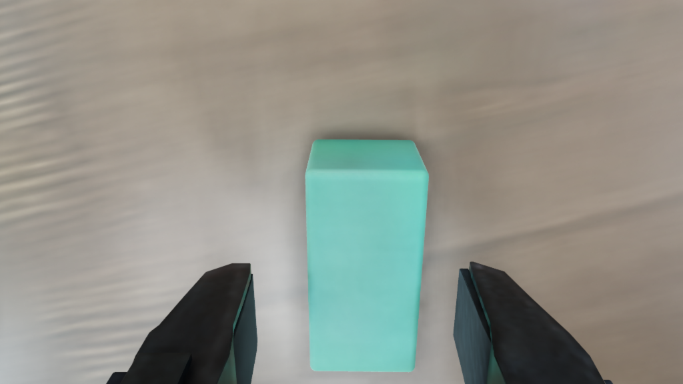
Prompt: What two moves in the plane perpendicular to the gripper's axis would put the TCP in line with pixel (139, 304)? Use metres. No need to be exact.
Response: left by 0.07 metres, down by 0.02 metres

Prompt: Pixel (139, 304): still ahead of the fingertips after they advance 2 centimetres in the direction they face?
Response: yes

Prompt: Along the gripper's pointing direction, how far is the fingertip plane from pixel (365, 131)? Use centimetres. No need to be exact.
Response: around 3 centimetres

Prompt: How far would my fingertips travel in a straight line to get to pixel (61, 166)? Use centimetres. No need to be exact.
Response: around 10 centimetres

